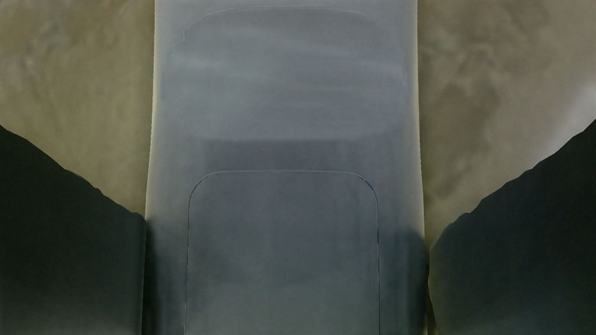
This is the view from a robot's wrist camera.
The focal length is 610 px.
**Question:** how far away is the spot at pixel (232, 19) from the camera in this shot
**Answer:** 0.092 m from the camera.

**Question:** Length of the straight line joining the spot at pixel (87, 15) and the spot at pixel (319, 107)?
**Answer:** I get 0.054 m.

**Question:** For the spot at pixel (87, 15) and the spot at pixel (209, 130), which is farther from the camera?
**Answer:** the spot at pixel (87, 15)

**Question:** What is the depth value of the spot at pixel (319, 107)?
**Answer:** It's roughly 0.093 m from the lens.

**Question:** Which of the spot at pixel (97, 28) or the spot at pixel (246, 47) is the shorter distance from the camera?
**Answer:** The spot at pixel (246, 47) is nearer the lens.

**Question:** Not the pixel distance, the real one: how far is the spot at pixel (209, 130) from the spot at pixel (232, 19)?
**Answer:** Best guess: 0.017 m.

